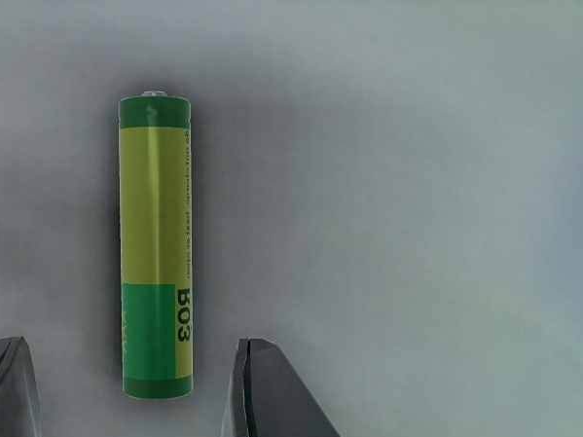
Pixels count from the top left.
With respect to the fingers, the point at (231, 261) is located on the right.
The lateral move that lines the hand up with the point at (570, 183) is 2.5 in right.
Distance from the fingertips to the yellow-green battery located at (169, 342): 1.0 in.
Along the gripper's pointing direction, the point at (231, 261) lies ahead of the fingertips by 1.4 in.
Only counting the approach direction, the point at (570, 183) is forward of the fingertip plane by 1.7 in.
The distance from the fingertips to the point at (93, 205) is 1.6 in.
